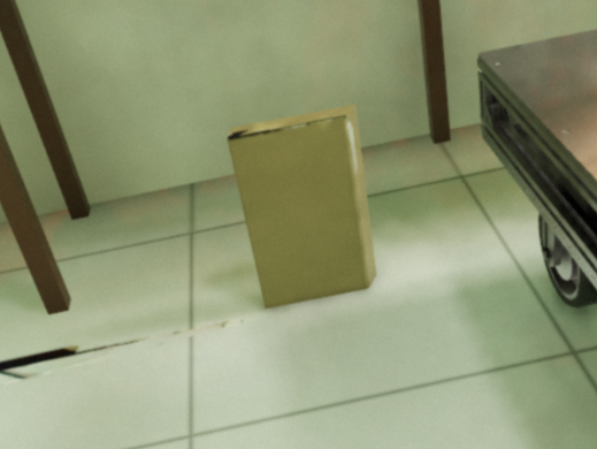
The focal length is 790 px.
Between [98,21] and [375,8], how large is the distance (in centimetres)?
60.1

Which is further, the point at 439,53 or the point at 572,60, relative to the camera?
the point at 439,53

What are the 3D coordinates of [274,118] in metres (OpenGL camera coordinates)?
(-0.056, 0.249, -1.861)

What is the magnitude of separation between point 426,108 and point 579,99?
0.90 meters

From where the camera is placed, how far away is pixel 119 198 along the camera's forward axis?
1.92 meters

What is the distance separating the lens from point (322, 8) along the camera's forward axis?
1.75 metres

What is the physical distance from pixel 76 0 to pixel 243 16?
0.35m

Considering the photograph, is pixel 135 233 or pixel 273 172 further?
pixel 135 233

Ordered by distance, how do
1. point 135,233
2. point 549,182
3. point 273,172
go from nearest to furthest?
1. point 549,182
2. point 273,172
3. point 135,233

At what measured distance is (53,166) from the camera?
1792mm

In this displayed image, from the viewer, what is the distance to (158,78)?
5.845ft

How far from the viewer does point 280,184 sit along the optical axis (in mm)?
1310

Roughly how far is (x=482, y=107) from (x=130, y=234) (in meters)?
0.87

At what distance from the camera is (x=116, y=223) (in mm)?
1812

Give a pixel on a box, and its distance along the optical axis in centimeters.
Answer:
(291, 230), 135.8 centimeters

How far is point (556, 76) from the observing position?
107.5 cm

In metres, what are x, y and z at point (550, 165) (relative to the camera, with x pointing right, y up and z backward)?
(0.363, 0.085, -1.133)

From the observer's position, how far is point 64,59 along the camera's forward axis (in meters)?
1.74
